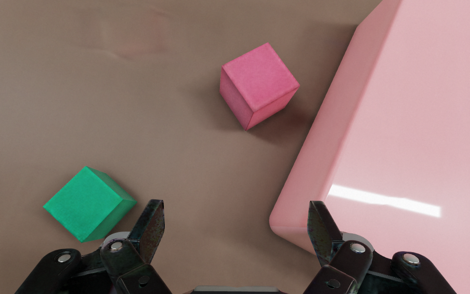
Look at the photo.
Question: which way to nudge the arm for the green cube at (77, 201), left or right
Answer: Left, that's it.

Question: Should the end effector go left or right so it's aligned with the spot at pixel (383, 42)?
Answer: Hmm, right.

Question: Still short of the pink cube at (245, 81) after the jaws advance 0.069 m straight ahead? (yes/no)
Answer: Yes.

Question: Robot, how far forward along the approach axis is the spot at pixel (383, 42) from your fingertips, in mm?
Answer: Still 121 mm.

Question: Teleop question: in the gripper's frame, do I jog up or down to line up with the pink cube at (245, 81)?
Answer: Go up.

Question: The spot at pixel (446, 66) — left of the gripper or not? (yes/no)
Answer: No.

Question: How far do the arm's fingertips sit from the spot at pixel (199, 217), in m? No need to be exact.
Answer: 0.14 m from the fingertips.

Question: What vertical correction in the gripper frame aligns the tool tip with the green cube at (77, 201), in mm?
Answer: The gripper should go 33 mm down.

